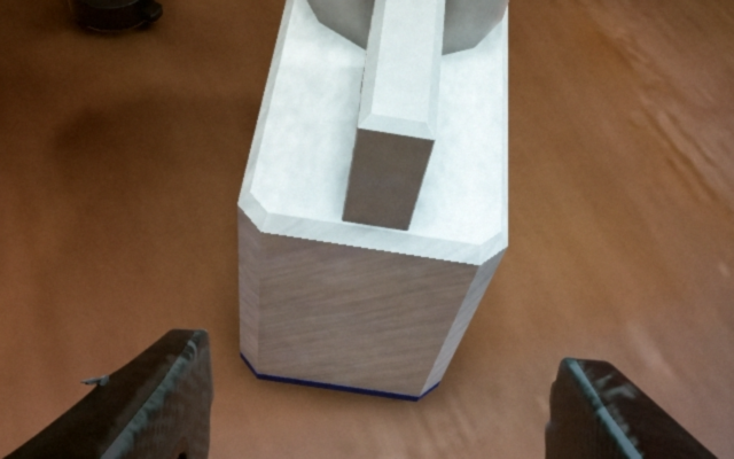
lateral move to align with the canister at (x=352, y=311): Left 0.009 m.
the spot at (x=211, y=228) offset from gripper (L/R): Left 0.058 m.
lateral correction for the spot at (x=693, y=168): Right 0.110 m.
